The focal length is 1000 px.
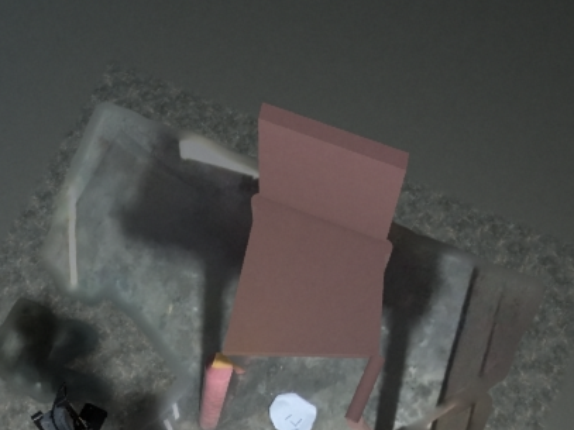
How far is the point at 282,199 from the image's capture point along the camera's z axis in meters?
2.439

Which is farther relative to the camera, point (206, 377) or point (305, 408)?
point (305, 408)

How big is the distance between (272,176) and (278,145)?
15.8cm

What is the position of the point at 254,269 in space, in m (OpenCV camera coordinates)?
(-0.077, 0.131, 2.386)

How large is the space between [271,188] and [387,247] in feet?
1.043

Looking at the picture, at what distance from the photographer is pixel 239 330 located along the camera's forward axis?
2321mm

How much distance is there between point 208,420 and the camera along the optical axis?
8.494 ft

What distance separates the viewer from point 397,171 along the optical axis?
2108mm

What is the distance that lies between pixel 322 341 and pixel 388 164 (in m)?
0.472

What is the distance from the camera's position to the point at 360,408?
2.263 m

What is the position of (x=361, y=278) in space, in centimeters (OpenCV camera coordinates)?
(17.7, 15.1, 238.3)

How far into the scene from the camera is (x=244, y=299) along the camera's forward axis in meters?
2.354

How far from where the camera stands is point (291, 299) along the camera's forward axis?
7.731 feet

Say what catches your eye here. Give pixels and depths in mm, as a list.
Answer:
- white paper disc [289, 419]: 2704 mm
- pink chair [295, 272]: 2386 mm

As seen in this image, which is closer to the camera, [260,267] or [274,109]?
[274,109]

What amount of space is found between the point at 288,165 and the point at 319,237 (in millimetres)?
238

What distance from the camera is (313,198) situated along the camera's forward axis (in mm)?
2367

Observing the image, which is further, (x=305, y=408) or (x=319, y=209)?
(x=305, y=408)
